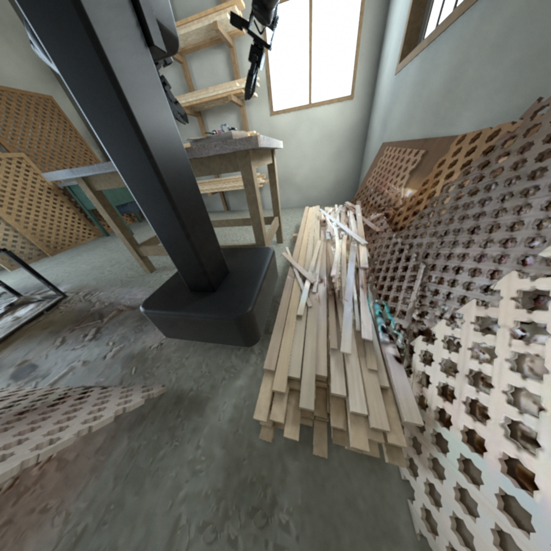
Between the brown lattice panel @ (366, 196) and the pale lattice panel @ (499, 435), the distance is 1669mm.
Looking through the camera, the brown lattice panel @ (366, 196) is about 1523mm away.
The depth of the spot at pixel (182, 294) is 796mm.
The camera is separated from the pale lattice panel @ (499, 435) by 316mm.
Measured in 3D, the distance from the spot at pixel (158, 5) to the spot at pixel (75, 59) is 316mm.
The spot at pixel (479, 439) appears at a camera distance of 362mm.
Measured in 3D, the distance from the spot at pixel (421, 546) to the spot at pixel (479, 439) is 334mm.
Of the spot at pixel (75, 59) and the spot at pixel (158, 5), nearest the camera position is the spot at pixel (75, 59).
